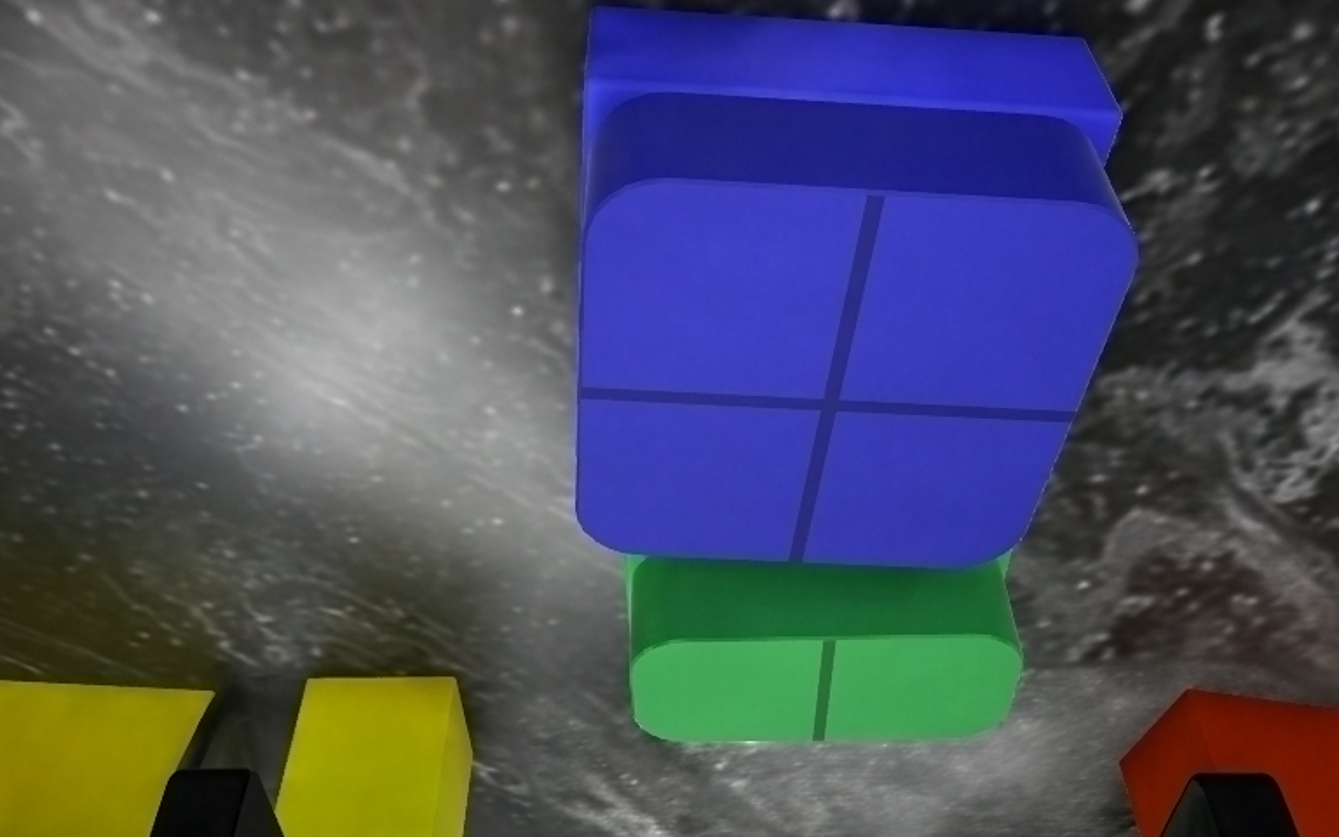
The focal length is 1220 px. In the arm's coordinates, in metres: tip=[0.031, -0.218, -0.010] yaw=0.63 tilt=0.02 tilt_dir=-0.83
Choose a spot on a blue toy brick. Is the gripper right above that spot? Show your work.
Blue toy brick: pixel (757, 394)
Spot straight below the gripper: (706, 455)
Offset right in the image ≈ 0.006 m
Offset up in the image ≈ 0.010 m
Image right, in the arm's axes = (cos(yaw), sin(yaw)) = (cos(0.63), sin(0.63)) = (0.808, 0.589)
Image up, in the arm's axes = (-sin(yaw), cos(yaw)) = (-0.589, 0.808)
Move = offset right · image right + offset up · image up = 0.006 · (0.808, 0.589) + 0.010 · (-0.589, 0.808) = (-0.001, 0.012) m
Goal = tip + move = (0.031, -0.218) + (-0.001, 0.012) = (0.030, -0.206) m
Distance to move = √((-0.001)² + 0.012²) = 0.012 m
Lined up (within 0.02 m)? 0.012 < 0.02, so yes
